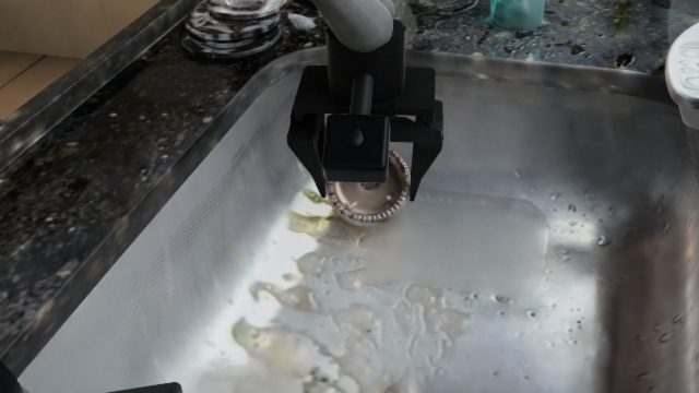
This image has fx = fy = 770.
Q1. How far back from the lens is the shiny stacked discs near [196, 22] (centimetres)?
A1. 66.7

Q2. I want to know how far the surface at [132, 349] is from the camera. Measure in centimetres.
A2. 48.5

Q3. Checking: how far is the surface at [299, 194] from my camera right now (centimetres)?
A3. 67.8

